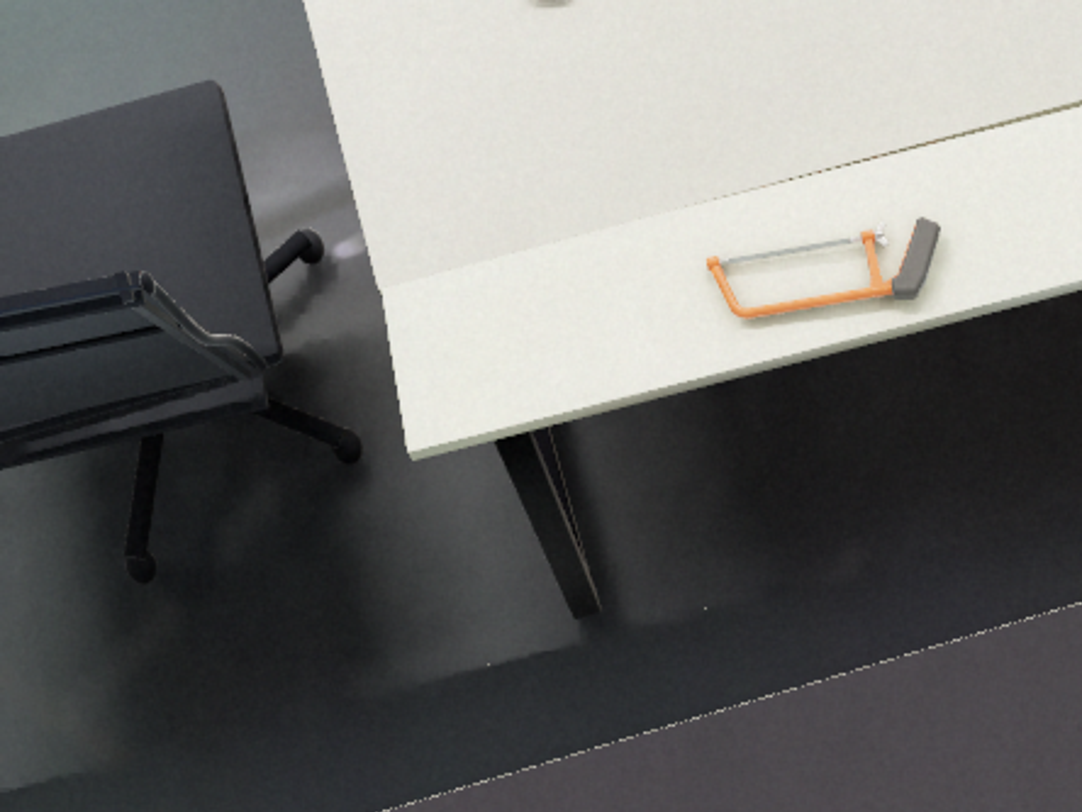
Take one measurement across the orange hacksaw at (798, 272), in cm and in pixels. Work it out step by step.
True size ≈ 23.0 cm
Opposite edges: (717, 283), (932, 256)
Size in pixels = √((932 - 717)² + (283 - 256)²) = 217 px
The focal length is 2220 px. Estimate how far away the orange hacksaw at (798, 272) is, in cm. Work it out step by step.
Depth = focal length × true size / size in pixels = 2220 × 23.0 / 217 = 235.3 cm
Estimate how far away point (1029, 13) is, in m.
2.474
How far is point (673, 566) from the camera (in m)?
3.045
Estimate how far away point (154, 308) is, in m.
2.264
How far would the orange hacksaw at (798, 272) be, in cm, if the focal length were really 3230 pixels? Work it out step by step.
Depth = focal length × true size / size in pixels = 3230 × 23.0 / 217 = 342.4 cm
